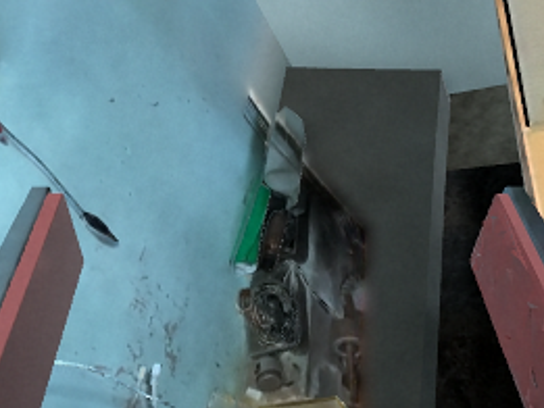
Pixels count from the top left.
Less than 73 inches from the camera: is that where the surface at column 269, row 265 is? yes
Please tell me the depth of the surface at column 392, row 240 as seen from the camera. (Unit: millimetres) Around 1026 millimetres.
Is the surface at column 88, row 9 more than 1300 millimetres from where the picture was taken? no
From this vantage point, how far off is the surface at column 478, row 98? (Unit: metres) Depth: 1.254 metres.
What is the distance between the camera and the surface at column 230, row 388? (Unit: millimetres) Somewhere near 947 millimetres.
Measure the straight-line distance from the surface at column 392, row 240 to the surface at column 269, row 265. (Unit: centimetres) They're about 22.7 centimetres apart.
